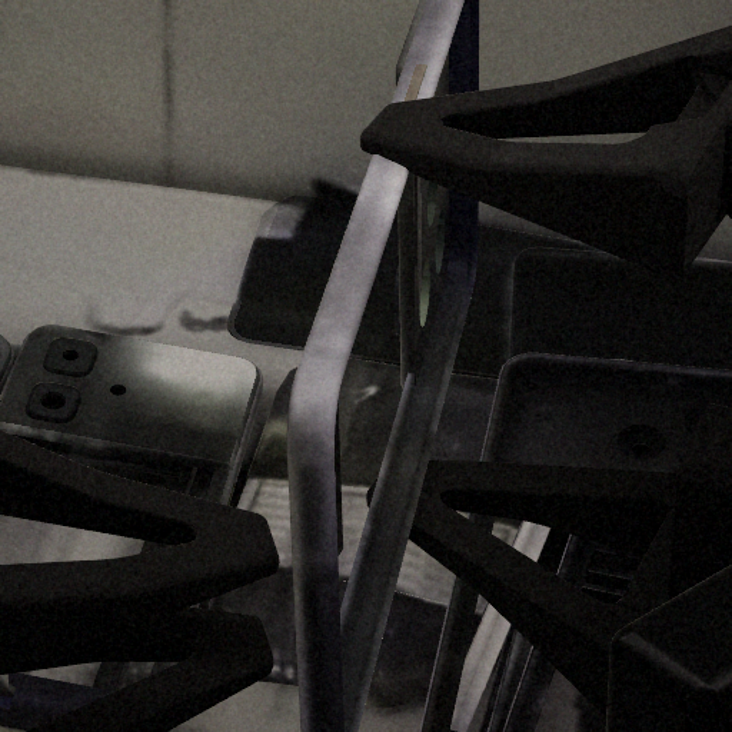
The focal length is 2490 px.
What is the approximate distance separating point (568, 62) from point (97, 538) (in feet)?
0.78

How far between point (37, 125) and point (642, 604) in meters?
0.49

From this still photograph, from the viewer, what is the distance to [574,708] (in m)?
0.76

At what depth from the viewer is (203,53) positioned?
896 millimetres

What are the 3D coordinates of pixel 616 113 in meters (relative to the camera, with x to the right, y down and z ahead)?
(0.047, -0.048, 0.472)

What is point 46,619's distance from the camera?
0.43 m

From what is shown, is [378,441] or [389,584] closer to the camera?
[389,584]

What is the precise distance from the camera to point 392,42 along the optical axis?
0.88m

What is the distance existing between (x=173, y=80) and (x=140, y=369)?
0.417 ft

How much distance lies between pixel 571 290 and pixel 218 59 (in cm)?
15.2

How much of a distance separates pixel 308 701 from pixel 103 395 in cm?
39.5

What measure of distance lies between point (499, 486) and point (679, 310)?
1.234ft

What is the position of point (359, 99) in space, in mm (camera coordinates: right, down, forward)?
(-2, -96, 898)

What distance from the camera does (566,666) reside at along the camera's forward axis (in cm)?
49.4

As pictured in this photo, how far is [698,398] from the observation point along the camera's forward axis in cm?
75.8

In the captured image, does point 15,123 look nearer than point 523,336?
No

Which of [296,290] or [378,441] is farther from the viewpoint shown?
[296,290]

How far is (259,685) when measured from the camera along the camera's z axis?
761mm

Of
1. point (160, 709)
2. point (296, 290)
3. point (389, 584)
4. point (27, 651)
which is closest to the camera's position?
point (27, 651)

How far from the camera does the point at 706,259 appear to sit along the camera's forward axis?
0.92 m

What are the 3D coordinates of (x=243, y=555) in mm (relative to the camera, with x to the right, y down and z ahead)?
(-23, 35, 459)

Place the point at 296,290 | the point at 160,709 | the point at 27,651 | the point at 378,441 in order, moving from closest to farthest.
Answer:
the point at 27,651 < the point at 160,709 < the point at 378,441 < the point at 296,290

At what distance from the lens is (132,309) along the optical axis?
2.911ft
